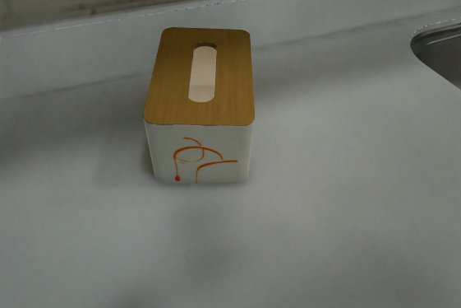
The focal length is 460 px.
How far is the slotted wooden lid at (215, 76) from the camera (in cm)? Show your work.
Physical size ≈ 12.4 cm
Endpoints: (152, 75), (252, 77)
Apparent size = √((252 − 152)² + (77 − 75)²) = 100 px
Distance from the camera = focal length × physical size / apparent size = 460 × 12.4 / 100 = 57.0 cm
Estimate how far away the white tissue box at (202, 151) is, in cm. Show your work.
Physical size ≈ 11.7 cm
Endpoints: (149, 151), (250, 151)
Apparent size = 250 − 149 = 101 px
Distance from the camera = focal length × physical size / apparent size = 460 × 11.7 / 101 = 53.3 cm
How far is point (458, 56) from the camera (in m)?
0.997
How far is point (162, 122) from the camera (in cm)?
50.2
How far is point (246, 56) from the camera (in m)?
0.616
